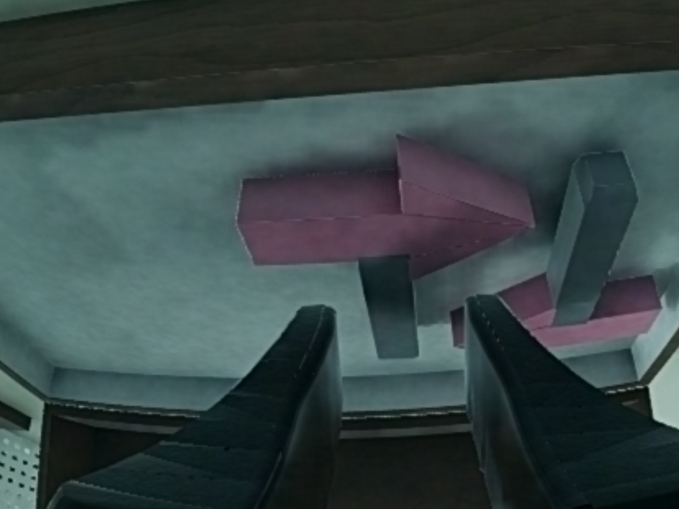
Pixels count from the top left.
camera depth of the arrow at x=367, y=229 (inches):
4
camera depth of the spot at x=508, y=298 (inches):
6
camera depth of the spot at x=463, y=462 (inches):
8
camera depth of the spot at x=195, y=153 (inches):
4
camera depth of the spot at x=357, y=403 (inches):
7
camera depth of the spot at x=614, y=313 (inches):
5
